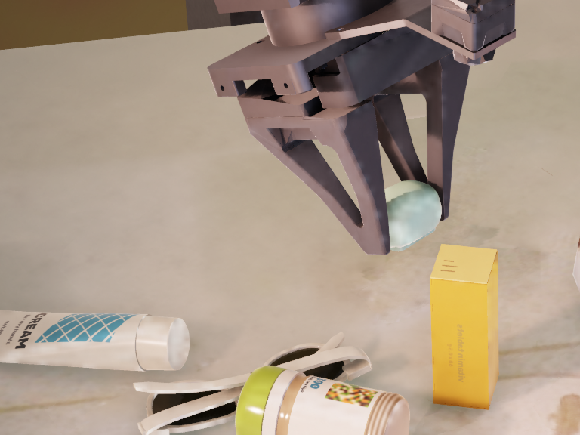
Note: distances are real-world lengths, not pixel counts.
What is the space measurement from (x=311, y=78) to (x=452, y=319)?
0.190m

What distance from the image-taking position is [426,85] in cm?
113.9

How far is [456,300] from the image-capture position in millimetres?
1278

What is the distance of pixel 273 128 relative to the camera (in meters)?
1.131

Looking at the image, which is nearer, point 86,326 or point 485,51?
point 485,51

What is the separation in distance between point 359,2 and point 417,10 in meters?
0.032

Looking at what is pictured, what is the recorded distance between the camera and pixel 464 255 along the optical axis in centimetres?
128.6

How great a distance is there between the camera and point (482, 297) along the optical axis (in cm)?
127.3

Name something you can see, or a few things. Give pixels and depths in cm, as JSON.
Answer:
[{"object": "pale green rounded block", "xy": [418, 198], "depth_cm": 114.8}, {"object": "small yellow carton", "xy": [470, 374], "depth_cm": 130.3}]

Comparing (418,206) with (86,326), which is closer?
(418,206)

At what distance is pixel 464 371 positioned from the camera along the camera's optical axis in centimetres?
130.3

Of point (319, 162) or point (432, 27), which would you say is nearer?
point (432, 27)

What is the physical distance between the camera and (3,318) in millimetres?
1389

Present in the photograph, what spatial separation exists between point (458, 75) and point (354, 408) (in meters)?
0.197

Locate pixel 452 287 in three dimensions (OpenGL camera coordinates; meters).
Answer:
(0.078, -0.034, -1.274)

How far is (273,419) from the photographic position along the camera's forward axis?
1.263m

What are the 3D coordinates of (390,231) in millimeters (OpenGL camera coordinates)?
(43, -6, -1143)

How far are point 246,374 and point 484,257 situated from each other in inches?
5.19
